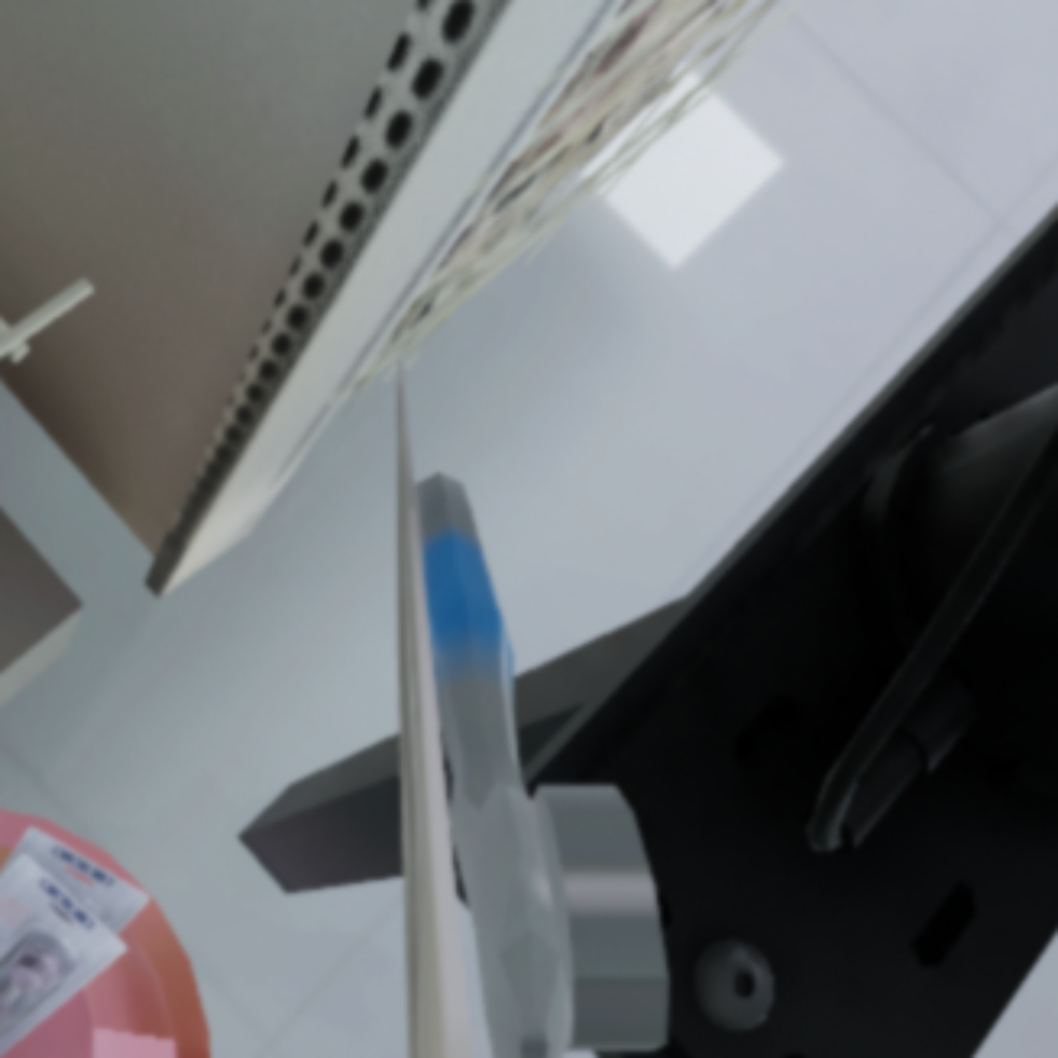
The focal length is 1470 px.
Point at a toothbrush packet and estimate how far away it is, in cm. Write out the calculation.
Position in the image: (593, 923)
Endpoints: (407, 982), (669, 975)
Span in the image = sqrt((669 - 407)^2 + (982 - 975)^2) = 262 px
Physical span: about 1.6 cm
Depth = focal length * physical span / span in the image = 1470 * 1.6 / 262 = 9.0 cm
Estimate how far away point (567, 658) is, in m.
0.447
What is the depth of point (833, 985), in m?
0.222
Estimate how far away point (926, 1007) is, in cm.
22.4
